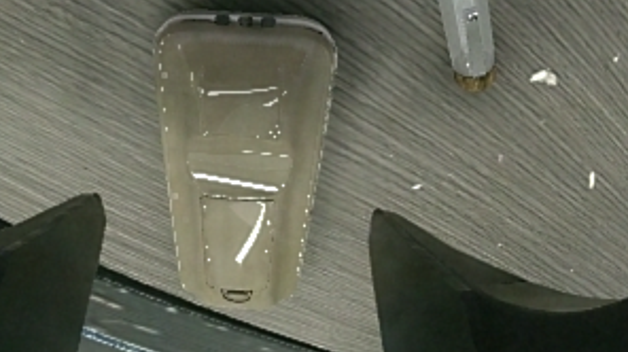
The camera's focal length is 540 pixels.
What distance separates the beige battery cover located at (245, 225) from the camera?
1. 0.174 metres 2. 0.343 metres 3. 0.677 metres 4. 0.088 metres
=> 1. 0.174 metres
Can the hand, opened 0.03 metres, get around the beige remote located at (219, 107)?
1. Yes 2. No
=> 2. No
